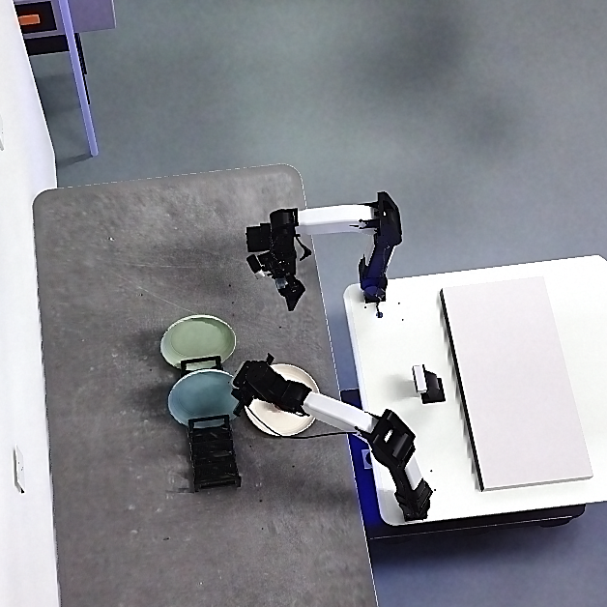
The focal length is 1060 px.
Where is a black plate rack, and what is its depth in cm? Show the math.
Location: (210, 460)
Edge pixels: (209, 416), (218, 487)
Apparent size = sqrt((218 - 209)^2 + (487 - 416)^2) = 72 px
Physical size ≈ 17.9 cm
Depth = focal length * physical size / apparent size = 1060 * 17.9 / 72 = 263.5 cm
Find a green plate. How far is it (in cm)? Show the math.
Location: (216, 341)
Edge pixels: (160, 346), (234, 334)
Apparent size = sqrt((234 - 160)^2 + (346 - 334)^2) = 75 px
Physical size ≈ 19.3 cm
Depth = focal length * physical size / apparent size = 1060 * 19.3 / 75 = 272.8 cm
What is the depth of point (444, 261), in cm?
373.1
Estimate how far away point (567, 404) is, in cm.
269.1
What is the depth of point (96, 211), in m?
2.99
